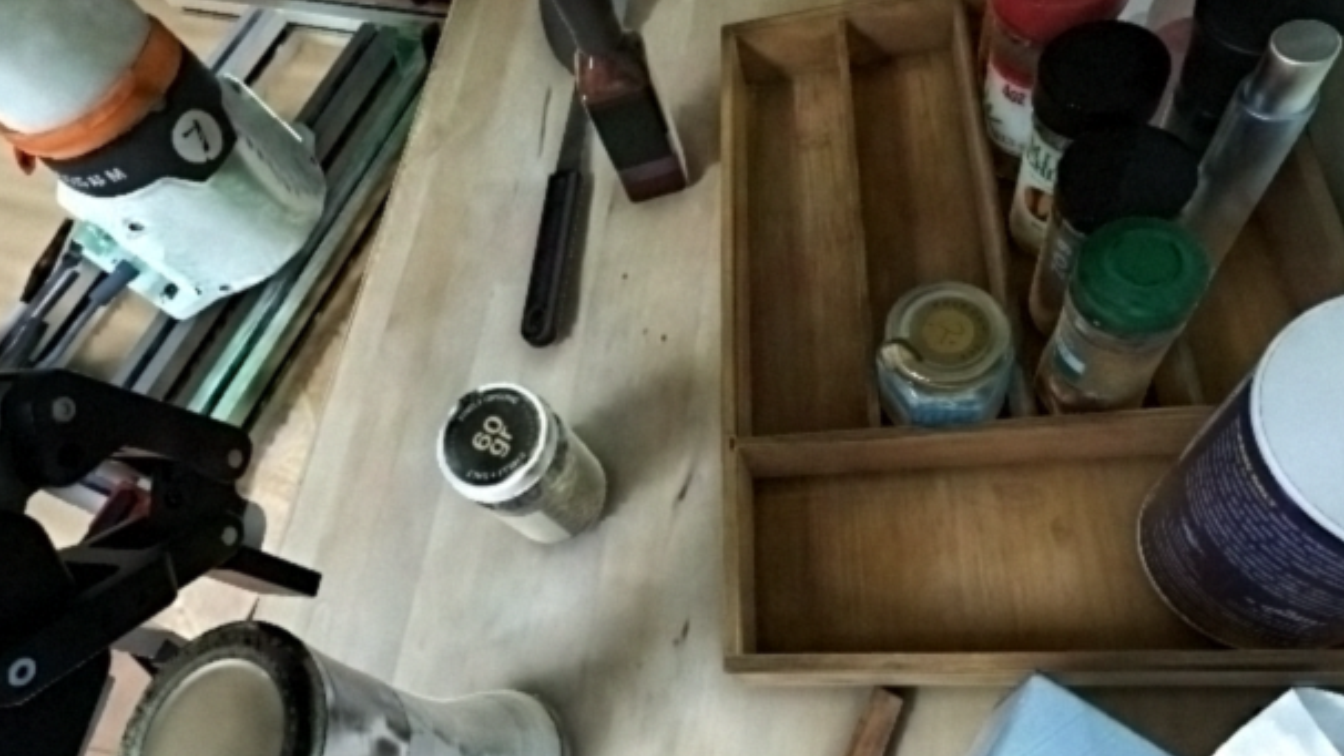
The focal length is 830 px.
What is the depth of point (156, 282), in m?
0.643
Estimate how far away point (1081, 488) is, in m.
0.370
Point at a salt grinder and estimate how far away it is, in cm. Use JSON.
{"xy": [353, 752], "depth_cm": 23.6}
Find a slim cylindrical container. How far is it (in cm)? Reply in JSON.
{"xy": [1236, 182], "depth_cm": 31.4}
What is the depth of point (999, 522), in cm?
37.2
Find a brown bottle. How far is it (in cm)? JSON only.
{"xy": [611, 54], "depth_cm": 42.0}
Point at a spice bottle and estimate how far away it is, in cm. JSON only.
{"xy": [1087, 382], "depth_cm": 33.4}
